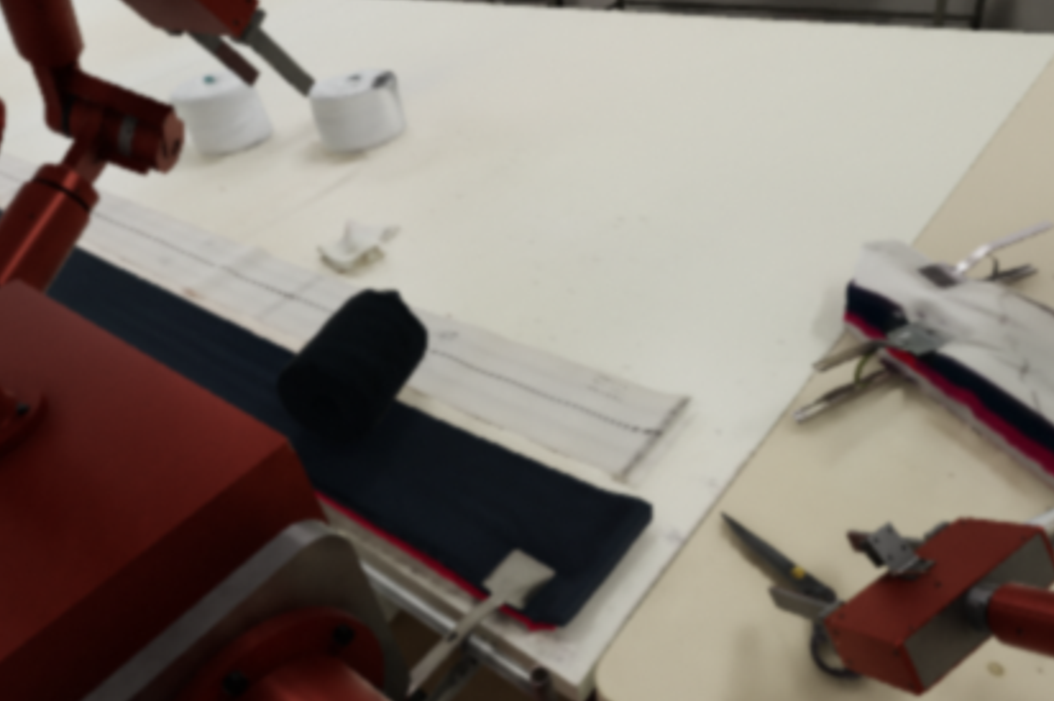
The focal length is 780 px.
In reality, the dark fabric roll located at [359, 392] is 12.9 cm wide.
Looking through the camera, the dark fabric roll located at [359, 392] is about 91.7 cm away.
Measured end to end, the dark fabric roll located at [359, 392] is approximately 20.1 cm.
